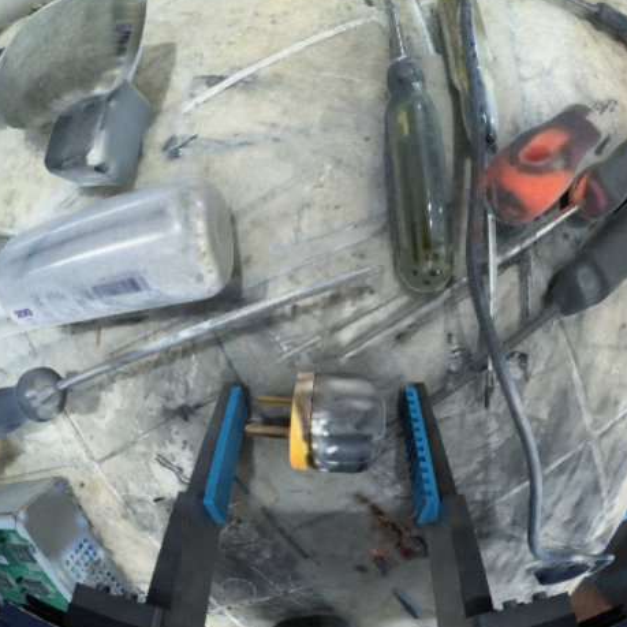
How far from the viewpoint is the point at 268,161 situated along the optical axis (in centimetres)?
13.5

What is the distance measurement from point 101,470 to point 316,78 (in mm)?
215

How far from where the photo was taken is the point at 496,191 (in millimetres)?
108

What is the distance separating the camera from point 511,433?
5.52 inches

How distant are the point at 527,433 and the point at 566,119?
125 millimetres

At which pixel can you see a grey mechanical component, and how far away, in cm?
(94, 49), 8.7 cm

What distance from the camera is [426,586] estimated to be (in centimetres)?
15.1

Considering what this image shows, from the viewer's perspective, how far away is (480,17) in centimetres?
10.6

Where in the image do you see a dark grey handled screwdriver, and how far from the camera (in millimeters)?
[616,261], 106 millimeters

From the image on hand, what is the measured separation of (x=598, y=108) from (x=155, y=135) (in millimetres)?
203

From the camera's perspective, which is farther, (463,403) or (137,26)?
(463,403)

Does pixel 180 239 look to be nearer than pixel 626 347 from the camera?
Yes

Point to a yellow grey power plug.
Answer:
(340, 441)

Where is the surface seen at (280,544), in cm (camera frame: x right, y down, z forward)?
(-1.8, 11.5, 15.3)

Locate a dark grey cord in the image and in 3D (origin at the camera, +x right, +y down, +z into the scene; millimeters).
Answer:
(518, 407), at (70, 32, 106)

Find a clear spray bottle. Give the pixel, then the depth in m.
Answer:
(196, 250), 0.100 m

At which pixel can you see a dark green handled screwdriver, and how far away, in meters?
[413,194], 0.114 meters

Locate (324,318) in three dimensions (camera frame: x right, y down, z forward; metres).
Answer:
(0.004, 0.002, 0.140)

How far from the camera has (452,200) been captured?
13.2 cm

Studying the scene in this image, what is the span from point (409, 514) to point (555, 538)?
3.93 inches

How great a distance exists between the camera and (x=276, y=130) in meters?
0.133

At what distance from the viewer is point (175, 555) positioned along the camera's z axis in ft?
0.232

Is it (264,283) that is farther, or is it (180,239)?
(264,283)
